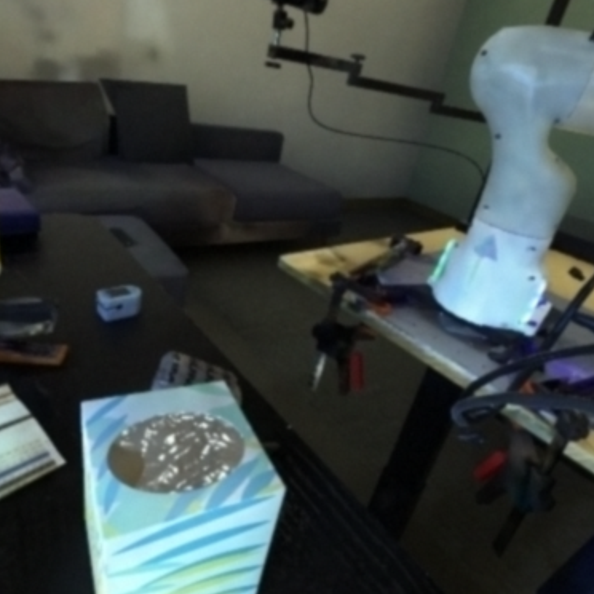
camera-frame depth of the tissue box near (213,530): 0.273 m
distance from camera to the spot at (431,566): 1.214 m
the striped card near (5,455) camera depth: 0.395 m
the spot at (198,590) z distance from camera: 0.297 m
